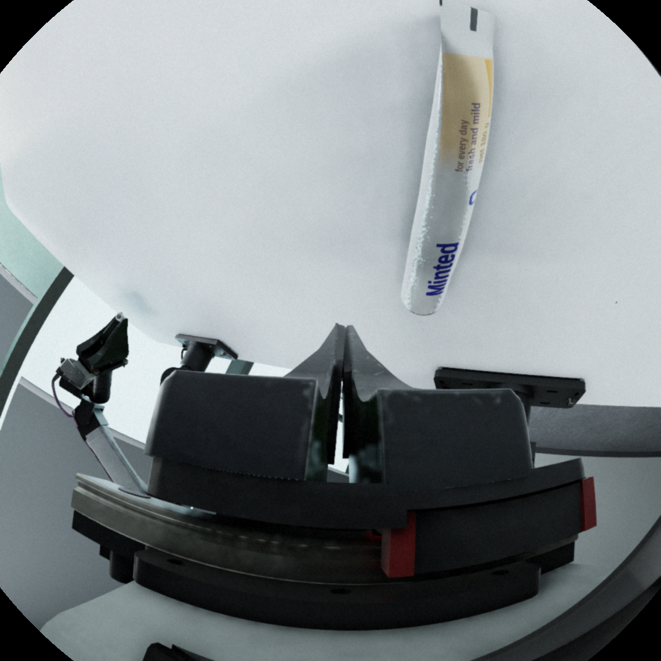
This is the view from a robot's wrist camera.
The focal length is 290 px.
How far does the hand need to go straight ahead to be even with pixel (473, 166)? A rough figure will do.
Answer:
Close to 4 centimeters.
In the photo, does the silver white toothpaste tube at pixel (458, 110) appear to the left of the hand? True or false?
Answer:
false
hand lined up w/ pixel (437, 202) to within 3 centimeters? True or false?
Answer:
false
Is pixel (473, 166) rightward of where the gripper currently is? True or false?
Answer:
true
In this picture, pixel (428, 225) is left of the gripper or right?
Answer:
Should be right.
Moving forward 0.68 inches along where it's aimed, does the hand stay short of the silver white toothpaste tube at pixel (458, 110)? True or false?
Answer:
true
